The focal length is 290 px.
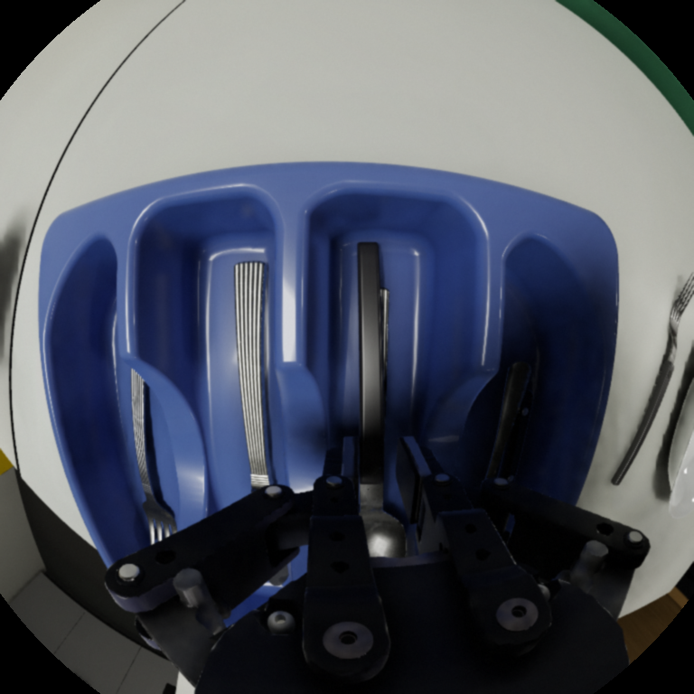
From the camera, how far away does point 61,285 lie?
0.088 m

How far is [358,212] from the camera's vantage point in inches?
4.03

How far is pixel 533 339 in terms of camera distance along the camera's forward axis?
0.444 ft

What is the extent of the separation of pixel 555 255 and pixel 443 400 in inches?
3.04

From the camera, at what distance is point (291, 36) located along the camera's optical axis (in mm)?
113

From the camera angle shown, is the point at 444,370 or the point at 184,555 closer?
the point at 184,555

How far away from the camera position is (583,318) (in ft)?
0.324

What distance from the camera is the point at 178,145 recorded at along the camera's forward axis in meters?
0.123

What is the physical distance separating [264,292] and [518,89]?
21.3cm

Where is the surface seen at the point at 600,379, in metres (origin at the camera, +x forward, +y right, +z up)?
(0.096, 0.113, -0.014)

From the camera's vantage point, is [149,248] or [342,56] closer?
[149,248]

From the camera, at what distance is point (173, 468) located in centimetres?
14.4

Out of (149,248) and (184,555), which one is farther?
(149,248)

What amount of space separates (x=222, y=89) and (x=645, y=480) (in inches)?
18.50

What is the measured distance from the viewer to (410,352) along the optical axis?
5.39 inches

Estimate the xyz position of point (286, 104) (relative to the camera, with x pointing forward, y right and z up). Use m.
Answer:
(0.122, -0.033, 0.135)

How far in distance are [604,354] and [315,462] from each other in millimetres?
146
